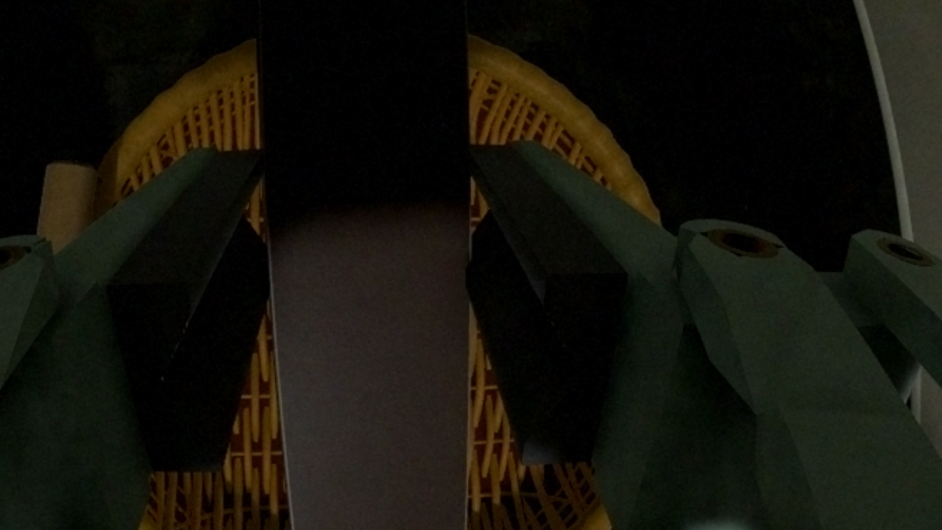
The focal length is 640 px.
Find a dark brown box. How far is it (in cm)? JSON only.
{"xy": [361, 20], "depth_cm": 8.6}
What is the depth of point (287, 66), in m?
0.09
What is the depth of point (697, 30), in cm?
25.2
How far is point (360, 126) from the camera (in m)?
0.09
